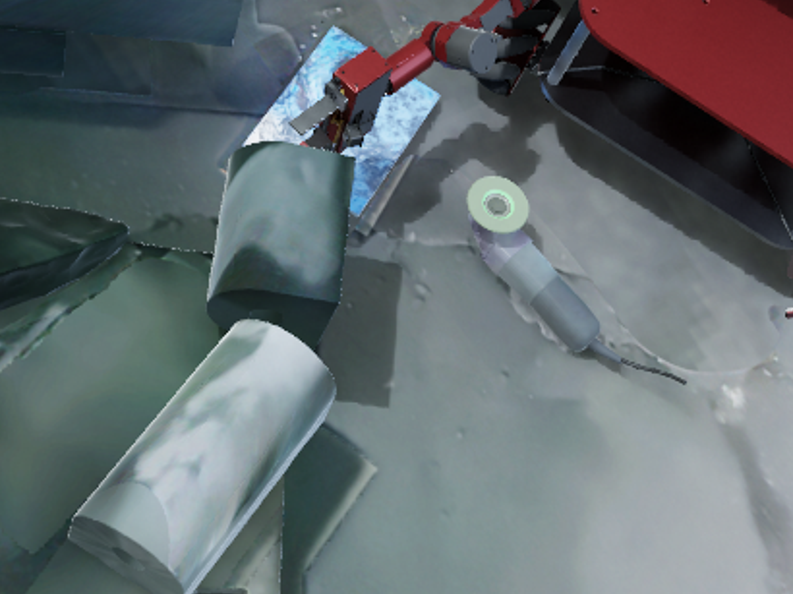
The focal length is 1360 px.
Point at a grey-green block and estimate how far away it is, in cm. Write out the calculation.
Pixel: (291, 240)
Opposite edges: (216, 233), (345, 252)
Size in pixels = √((345 − 216)² + (252 − 233)²) = 130 px
True size ≈ 17.5 cm
Distance = focal length × true size / size in pixels = 1360 × 17.5 / 130 = 183.1 cm
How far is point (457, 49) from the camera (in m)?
1.94
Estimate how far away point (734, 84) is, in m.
2.05
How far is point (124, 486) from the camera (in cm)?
159.1
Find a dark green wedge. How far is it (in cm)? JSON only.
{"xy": [60, 242], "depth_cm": 172.3}
